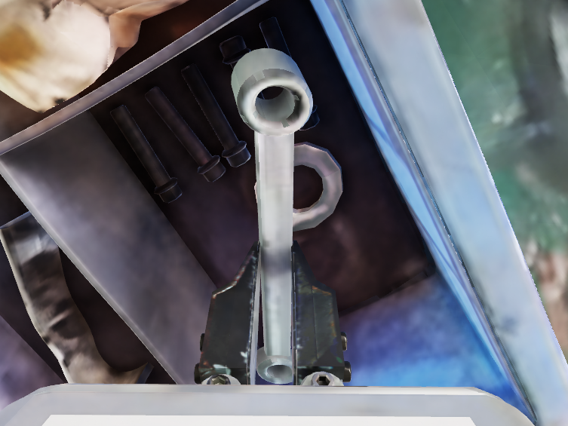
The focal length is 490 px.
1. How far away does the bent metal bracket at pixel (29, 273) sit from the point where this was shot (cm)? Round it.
21
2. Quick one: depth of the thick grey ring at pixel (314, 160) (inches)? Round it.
8
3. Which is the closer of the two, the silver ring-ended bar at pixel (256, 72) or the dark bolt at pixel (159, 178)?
silver ring-ended bar
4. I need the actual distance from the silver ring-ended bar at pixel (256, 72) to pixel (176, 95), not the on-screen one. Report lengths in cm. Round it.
9
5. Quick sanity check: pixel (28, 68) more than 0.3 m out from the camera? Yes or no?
No
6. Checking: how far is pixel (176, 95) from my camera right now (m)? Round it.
0.20
